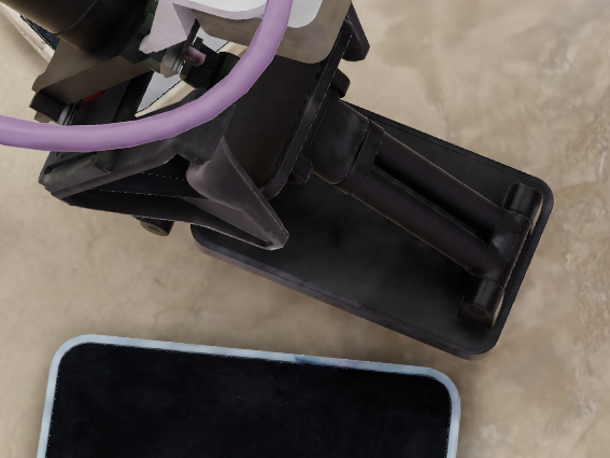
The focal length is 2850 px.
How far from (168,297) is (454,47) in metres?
0.15

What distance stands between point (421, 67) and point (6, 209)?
16.7 cm

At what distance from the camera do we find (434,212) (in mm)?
967

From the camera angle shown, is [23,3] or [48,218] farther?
[48,218]

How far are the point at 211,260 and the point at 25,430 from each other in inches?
3.72

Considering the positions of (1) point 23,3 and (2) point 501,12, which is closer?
(1) point 23,3

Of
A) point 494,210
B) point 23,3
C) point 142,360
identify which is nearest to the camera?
point 23,3

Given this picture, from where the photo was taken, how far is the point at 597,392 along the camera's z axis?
1049 mm

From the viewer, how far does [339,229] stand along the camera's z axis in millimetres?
1002

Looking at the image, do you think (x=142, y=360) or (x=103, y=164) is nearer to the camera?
(x=103, y=164)

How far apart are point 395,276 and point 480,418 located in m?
0.08

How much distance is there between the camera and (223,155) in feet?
2.91

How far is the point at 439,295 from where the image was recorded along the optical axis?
0.99m

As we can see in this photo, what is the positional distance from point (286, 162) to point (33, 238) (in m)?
0.18

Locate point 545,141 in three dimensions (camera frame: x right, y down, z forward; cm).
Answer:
(9.1, -3.3, 108.1)

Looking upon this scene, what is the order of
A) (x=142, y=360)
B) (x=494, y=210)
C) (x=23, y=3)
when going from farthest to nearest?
1. (x=142, y=360)
2. (x=494, y=210)
3. (x=23, y=3)

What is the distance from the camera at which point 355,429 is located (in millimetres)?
1032

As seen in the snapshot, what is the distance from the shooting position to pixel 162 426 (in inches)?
40.78

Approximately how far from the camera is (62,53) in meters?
0.91

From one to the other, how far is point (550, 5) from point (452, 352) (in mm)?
172

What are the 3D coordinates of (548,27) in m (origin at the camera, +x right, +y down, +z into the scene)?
(0.093, -0.077, 1.096)

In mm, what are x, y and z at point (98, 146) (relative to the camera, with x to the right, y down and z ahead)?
(-52, -21, 713)

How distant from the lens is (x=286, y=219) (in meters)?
1.00
